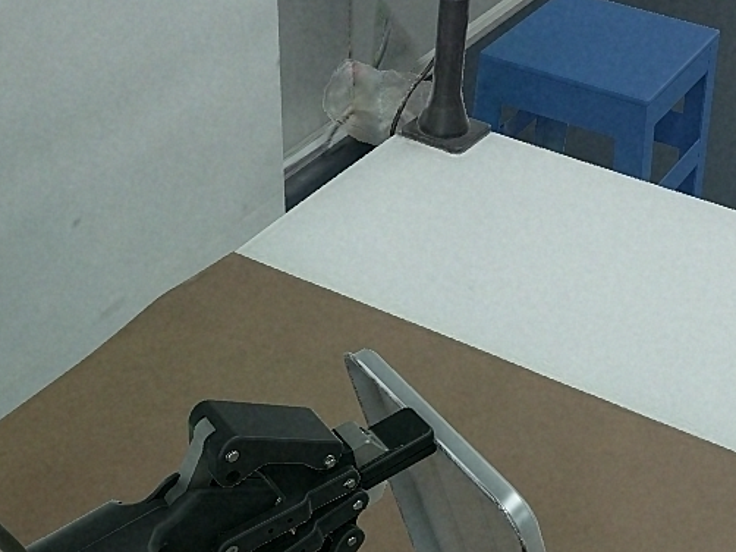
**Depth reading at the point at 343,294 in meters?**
1.069

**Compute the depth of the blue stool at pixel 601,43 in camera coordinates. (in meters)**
2.158

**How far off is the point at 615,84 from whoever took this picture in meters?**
2.035

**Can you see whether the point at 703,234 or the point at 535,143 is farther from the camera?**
point at 535,143

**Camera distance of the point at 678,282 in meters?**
1.083

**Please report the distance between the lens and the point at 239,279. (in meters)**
1.083

